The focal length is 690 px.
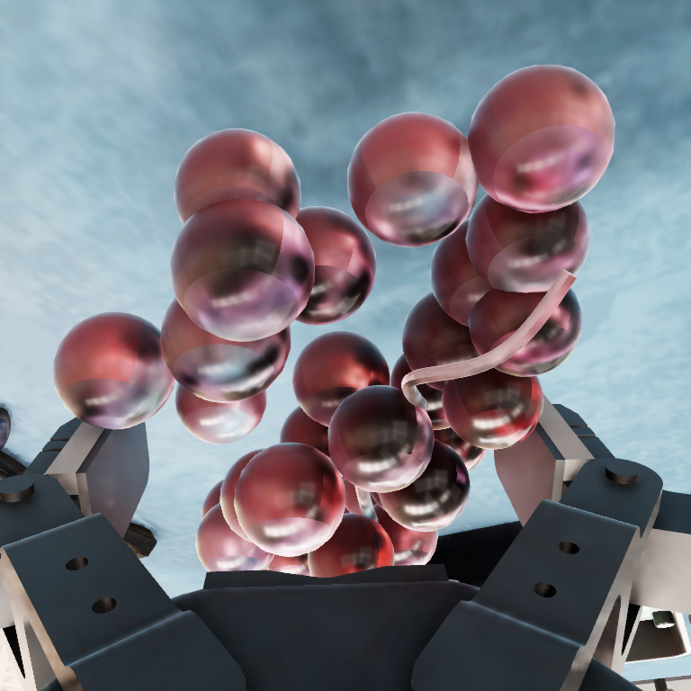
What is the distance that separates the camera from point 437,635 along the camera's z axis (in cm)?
6.6

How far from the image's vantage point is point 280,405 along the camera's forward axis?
275 millimetres

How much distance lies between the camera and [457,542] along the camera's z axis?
39.7cm

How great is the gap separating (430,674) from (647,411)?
0.856 feet

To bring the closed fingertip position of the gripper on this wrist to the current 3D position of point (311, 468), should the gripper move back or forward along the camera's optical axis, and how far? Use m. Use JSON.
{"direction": "back", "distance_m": 0.033}

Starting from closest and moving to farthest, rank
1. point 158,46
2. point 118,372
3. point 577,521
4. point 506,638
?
point 506,638, point 577,521, point 118,372, point 158,46

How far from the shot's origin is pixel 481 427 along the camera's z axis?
12.2cm

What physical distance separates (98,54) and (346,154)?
6.1 cm

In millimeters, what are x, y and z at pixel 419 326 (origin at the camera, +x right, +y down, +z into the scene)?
(14, -4, 128)

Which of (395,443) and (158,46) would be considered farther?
(158,46)

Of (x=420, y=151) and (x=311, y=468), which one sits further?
(x=311, y=468)

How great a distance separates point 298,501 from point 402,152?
2.40 inches

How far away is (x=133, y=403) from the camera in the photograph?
0.372ft

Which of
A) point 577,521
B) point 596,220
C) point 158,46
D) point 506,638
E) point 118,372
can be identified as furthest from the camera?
point 596,220

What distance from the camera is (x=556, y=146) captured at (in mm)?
87

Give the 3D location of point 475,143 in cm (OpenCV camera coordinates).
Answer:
(1.8, -2.7, 9.4)

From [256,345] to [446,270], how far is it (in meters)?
0.034

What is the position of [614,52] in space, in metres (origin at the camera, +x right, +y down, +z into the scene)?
(0.060, -0.065, 0.155)

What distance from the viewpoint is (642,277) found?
220 millimetres

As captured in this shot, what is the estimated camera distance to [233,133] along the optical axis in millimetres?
96

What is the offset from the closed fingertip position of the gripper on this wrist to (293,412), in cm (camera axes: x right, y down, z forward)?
(-0.7, -0.2, 0.4)

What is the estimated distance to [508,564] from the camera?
0.080 meters

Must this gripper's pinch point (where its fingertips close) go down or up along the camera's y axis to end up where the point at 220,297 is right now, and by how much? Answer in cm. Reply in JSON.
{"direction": "up", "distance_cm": 2.3}

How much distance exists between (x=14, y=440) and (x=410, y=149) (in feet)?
0.836

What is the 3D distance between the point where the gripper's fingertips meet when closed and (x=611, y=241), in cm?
10.9

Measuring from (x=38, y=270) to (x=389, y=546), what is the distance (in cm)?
13.0
